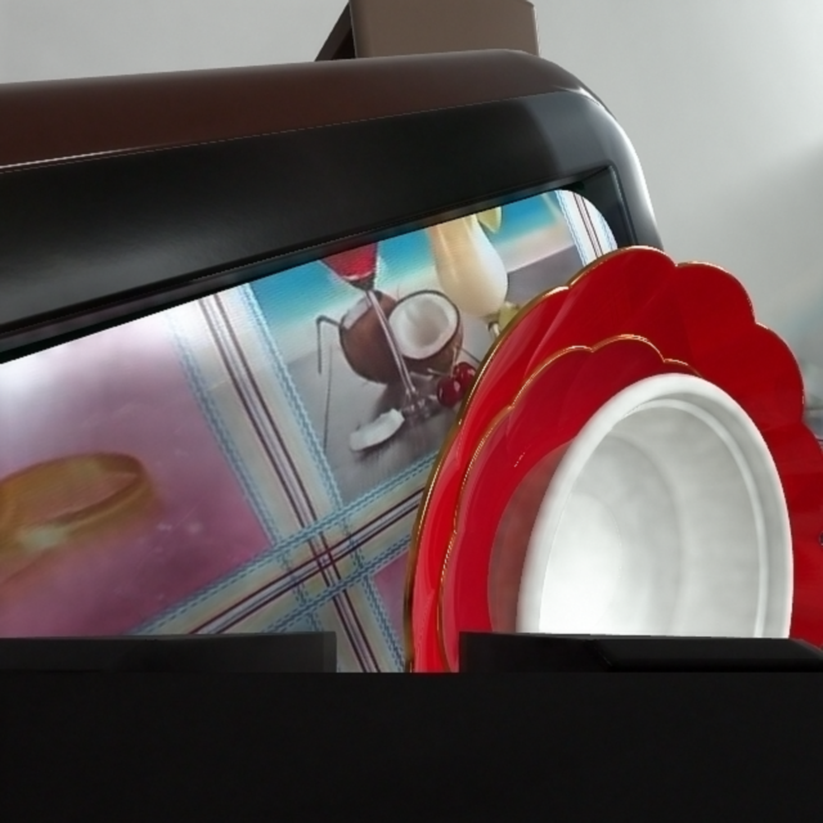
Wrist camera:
sideways offset pixel column 661, row 471 vs gripper 10 cm right
Is the robot's tool lined up with pixel column 680, row 445, allowing 4.9 cm of error? Write 1 for yes and 0 for no. 0
Would a 3.1 cm advance of the TCP along its approach vector fall short of pixel column 680, row 445? Write 1 for yes and 0 for no. 1
how far till the fingertips are even with pixel column 661, row 471 approximately 9 cm
